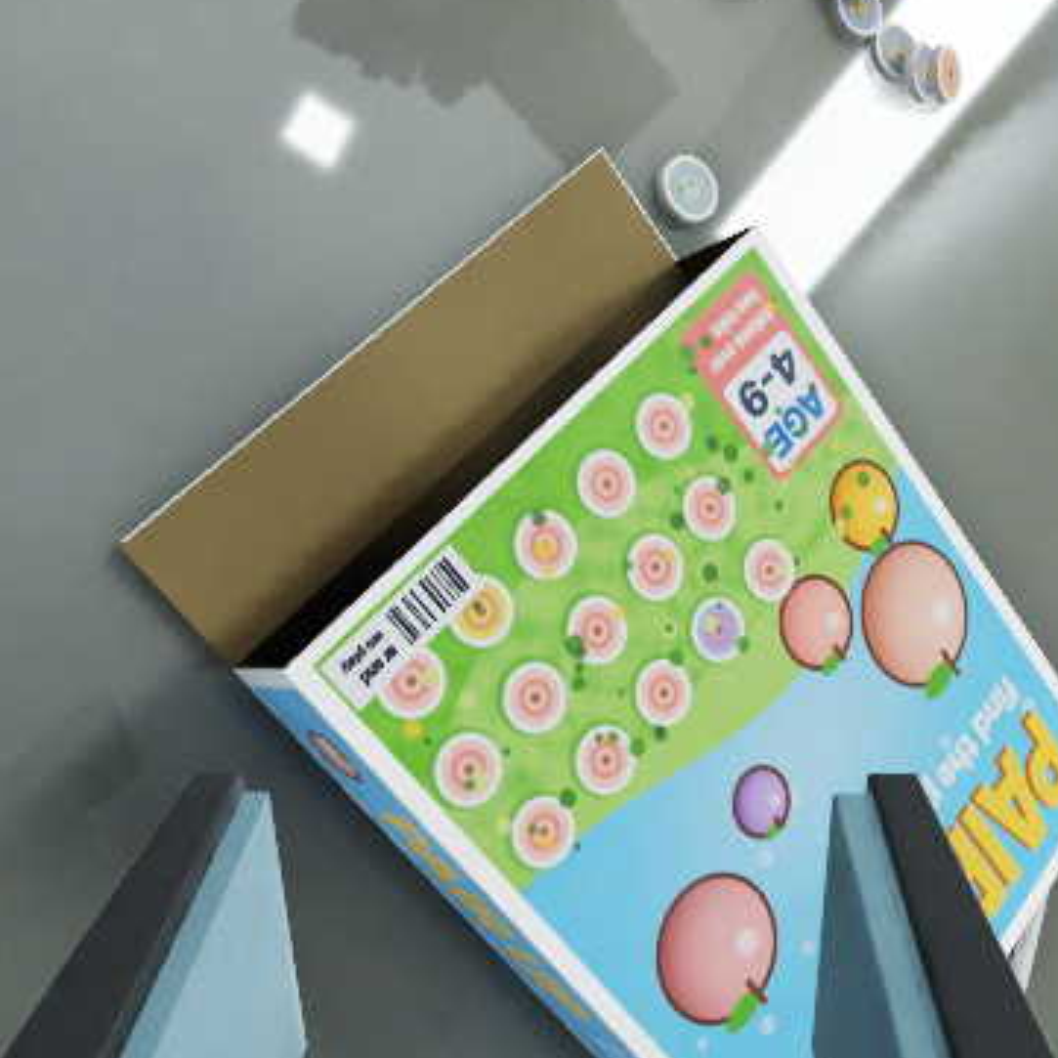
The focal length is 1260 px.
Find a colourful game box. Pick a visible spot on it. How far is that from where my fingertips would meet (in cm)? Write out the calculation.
Where the fingertips would meet: at (558, 923), depth ≈ 10.9 cm
Colourful game box: at (567, 452), depth ≈ 26.3 cm
Forward = object depth − fingertip depth = 26.3 − 10.9 = 15.4 cm
Right of the fingertips ≈ -0.7 cm
Down from the fingertips ≈ -5.5 cm
Distance = √(forward² + right² + down²) = √(15.4² + (-0.7)² + (-5.5)²) = 16.4 cm
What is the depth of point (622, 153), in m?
0.318
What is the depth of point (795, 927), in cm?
28.6
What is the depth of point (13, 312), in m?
0.242
